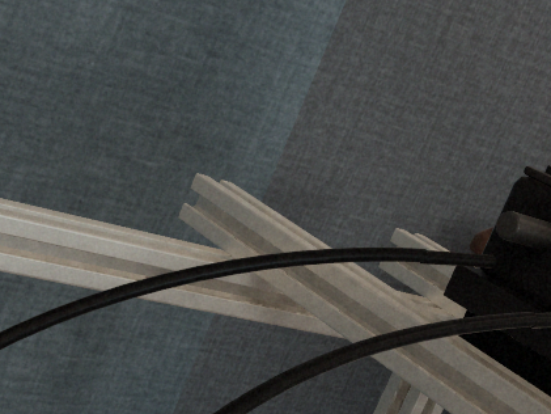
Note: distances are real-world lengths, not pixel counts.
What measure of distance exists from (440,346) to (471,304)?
0.056 feet

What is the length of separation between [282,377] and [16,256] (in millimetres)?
193

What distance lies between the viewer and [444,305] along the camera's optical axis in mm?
660

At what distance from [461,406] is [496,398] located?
0.038 feet

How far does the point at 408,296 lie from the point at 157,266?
0.487ft

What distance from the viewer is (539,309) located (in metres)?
0.48

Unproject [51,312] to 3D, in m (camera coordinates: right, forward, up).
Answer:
(-0.058, 0.391, -0.027)

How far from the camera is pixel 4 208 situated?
517 mm

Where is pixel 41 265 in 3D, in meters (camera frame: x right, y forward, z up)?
(-0.080, 0.518, -0.020)

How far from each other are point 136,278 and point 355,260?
14.0cm

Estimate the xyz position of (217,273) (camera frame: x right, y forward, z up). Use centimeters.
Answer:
(-1.5, 41.0, -1.8)

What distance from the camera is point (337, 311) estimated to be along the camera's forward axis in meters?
0.54

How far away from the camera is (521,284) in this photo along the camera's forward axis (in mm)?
492

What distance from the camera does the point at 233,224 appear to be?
0.60 metres

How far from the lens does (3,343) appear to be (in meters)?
0.39

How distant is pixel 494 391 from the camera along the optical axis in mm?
482

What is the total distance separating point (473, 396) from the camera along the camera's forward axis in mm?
495
